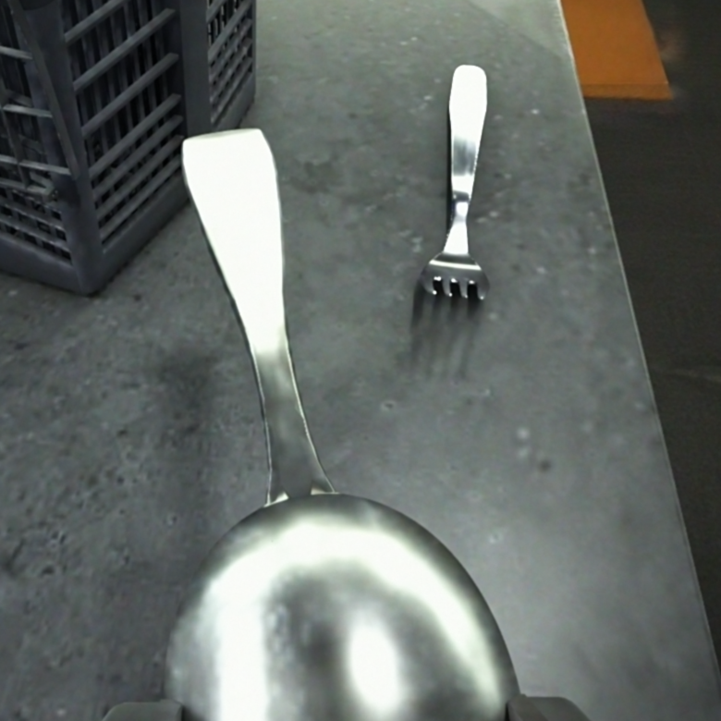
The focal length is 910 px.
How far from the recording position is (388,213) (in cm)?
35.7

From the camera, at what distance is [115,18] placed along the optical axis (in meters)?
0.273

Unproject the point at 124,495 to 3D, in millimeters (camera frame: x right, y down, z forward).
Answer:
(-69, 40, 264)

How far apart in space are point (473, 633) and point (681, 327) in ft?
5.583

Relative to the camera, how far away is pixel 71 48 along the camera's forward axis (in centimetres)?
25.9

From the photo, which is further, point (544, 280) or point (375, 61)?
point (375, 61)

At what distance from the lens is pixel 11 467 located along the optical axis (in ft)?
0.882

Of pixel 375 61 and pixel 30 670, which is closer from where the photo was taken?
pixel 30 670

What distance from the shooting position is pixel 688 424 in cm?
154.0

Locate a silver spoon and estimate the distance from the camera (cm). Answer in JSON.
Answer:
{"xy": [328, 666], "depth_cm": 8.5}

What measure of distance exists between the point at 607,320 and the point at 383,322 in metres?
0.079

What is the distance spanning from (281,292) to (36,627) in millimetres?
145

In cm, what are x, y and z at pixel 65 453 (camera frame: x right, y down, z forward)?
(-9.0, 2.8, 27.3)

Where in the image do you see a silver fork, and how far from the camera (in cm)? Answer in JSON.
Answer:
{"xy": [467, 145], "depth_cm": 37.6}

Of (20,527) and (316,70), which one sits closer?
(20,527)

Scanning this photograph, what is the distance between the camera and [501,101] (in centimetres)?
41.3

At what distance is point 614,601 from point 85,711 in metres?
0.142

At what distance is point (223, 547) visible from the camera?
0.101m

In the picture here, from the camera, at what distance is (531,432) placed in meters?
0.288
